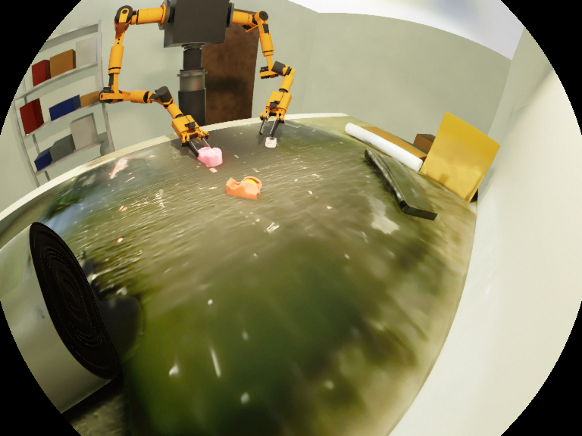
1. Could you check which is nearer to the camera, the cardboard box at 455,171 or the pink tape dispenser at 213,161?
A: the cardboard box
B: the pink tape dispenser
B
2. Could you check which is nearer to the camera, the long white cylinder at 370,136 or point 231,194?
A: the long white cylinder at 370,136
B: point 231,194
B
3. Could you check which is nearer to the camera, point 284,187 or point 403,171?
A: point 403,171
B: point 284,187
B
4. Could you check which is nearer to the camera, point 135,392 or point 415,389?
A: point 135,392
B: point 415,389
A
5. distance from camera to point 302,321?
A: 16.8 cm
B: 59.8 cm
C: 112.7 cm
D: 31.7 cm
D
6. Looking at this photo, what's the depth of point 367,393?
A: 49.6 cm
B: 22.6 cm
B
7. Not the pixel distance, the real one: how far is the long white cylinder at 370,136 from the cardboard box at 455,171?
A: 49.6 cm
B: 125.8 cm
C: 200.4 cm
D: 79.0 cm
A
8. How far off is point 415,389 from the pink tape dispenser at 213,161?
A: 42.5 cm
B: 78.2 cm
B
